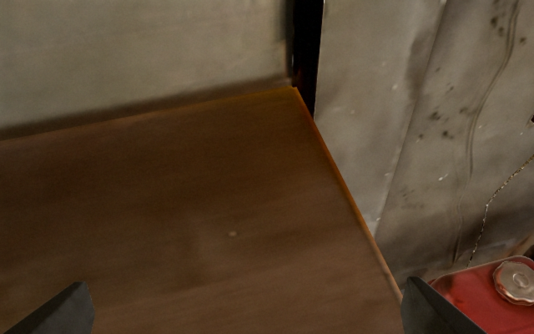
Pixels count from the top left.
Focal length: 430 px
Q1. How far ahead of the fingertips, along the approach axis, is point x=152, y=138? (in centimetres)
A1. Approx. 31.4 cm.

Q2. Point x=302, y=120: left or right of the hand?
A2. Right.

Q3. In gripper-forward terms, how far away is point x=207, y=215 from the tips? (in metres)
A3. Approx. 0.220 m.

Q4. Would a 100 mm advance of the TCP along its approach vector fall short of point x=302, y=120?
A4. Yes.

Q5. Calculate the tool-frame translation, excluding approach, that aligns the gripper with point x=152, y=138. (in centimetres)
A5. 11.4 cm left, 11.4 cm down.

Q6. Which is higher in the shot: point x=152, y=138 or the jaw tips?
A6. Point x=152, y=138.

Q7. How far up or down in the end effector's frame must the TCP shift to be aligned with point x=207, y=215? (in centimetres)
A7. 14.3 cm down.

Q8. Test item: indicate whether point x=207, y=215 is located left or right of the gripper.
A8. Left.

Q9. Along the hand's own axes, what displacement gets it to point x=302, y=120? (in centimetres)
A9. 4.4 cm right, 10.3 cm down, 33.4 cm forward.

